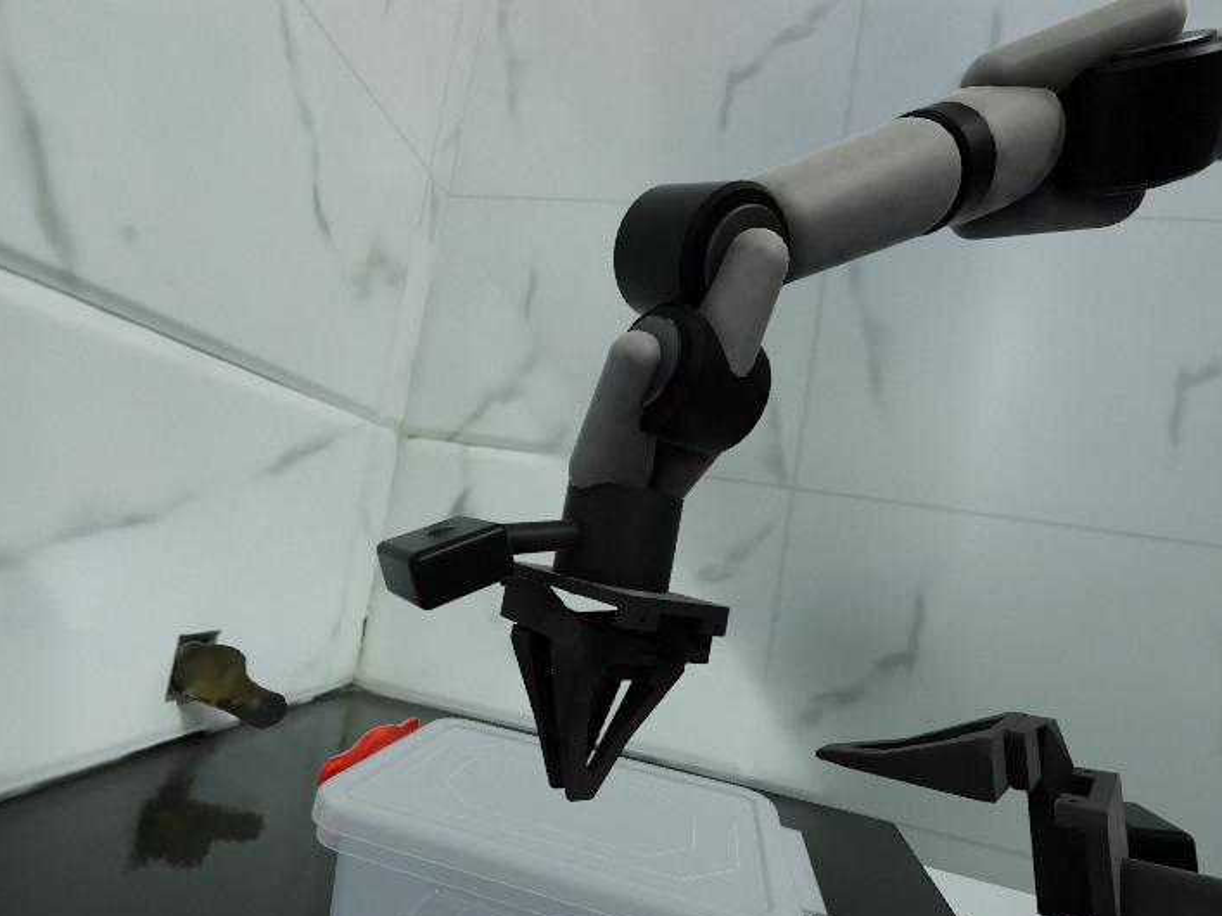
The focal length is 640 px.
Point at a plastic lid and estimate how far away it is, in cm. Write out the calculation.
Location: (643, 858)
Edge pixels: (366, 757), (820, 895)
Apparent span = sqrt((820 - 366)^2 + (895 - 757)^2) = 475 px
Actual span: about 20.6 cm
Depth = focal length * actual span / apparent span = 640 * 20.6 / 475 = 27.8 cm
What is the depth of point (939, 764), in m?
0.23
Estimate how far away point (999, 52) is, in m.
0.34
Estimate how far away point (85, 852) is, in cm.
35.1
